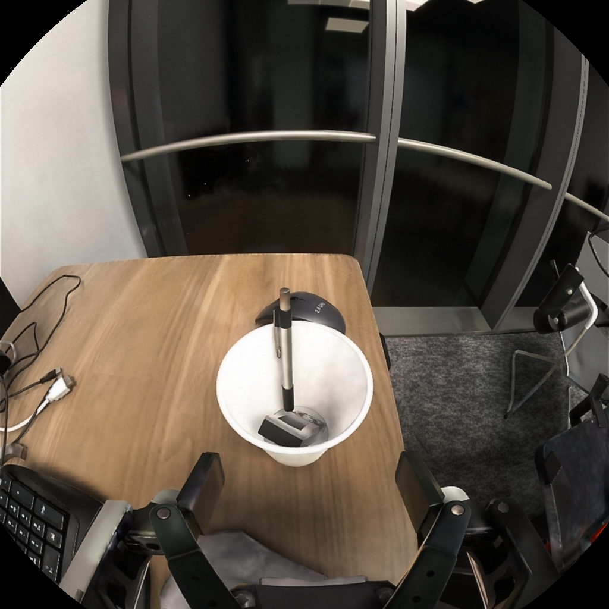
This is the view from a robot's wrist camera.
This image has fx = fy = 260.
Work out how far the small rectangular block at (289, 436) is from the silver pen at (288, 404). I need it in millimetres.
approx 58mm
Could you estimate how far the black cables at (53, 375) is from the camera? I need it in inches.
8.8in.
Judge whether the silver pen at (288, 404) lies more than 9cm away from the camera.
yes
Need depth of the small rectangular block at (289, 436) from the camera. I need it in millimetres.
The depth is 142mm.
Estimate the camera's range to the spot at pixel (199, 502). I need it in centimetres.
I'd estimate 7.2cm.
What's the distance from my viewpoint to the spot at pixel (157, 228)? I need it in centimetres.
Roughly 106.6cm from the viewpoint.
